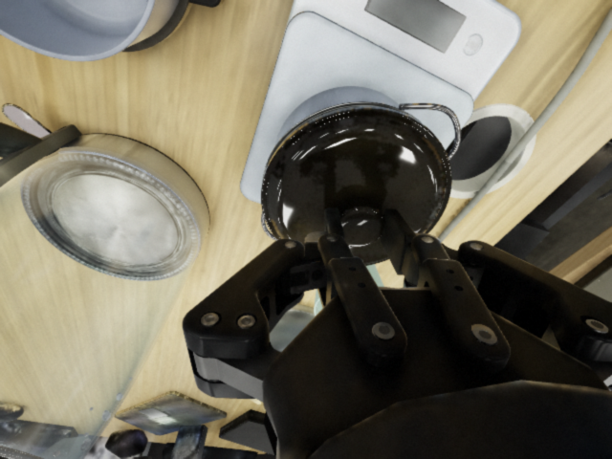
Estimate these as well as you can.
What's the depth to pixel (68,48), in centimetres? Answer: Looks like 16.6 cm.
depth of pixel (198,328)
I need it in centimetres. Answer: Somewhere near 7.7 cm.
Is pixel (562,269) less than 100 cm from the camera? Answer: yep
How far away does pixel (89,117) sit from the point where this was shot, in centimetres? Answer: Roughly 24.3 cm.
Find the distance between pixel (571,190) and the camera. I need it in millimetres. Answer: I'd estimate 1028 mm.
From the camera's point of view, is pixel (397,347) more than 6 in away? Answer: nope
